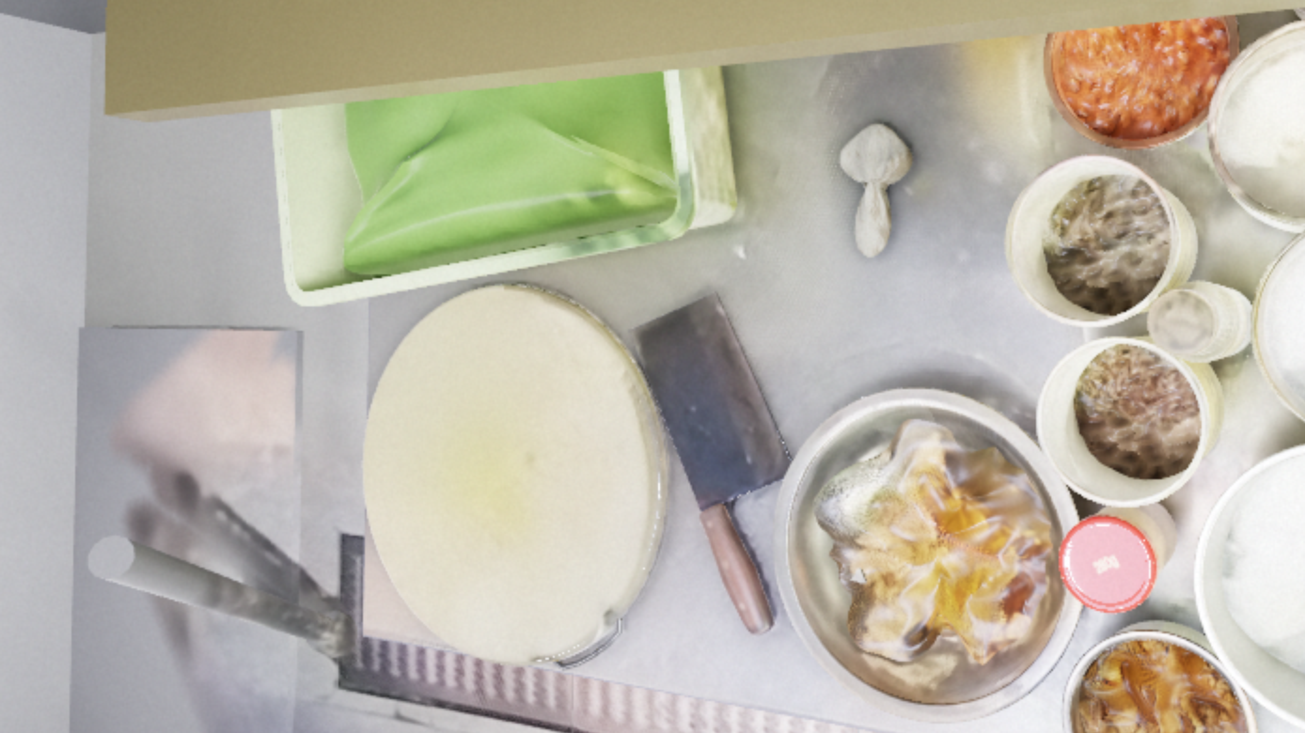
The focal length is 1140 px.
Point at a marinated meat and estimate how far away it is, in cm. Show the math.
Position in the image: (920, 536)
Endpoints: (904, 423), (973, 657)
Size in pixels = sqrt((973 - 904)^2 + (657 - 423)^2) = 244 px
True size: about 20.0 cm
Depth = focal length * true size / size in pixels = 1140 * 20.0 / 244 = 93.4 cm
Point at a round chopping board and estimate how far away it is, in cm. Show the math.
Position in the image: (514, 493)
Endpoints: (499, 663), (533, 286)
Size in pixels = sqrt((533 - 499)^2 + (663 - 286)^2) = 379 px
True size: about 37.9 cm
Depth = focal length * true size / size in pixels = 1140 * 37.9 / 379 = 114.0 cm
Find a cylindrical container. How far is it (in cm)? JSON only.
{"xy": [1108, 442], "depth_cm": 87.2}
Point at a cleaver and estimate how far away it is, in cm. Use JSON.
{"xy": [698, 359], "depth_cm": 106.1}
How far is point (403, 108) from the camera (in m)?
1.082
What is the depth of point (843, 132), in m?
1.009
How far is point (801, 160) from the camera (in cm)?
102.5
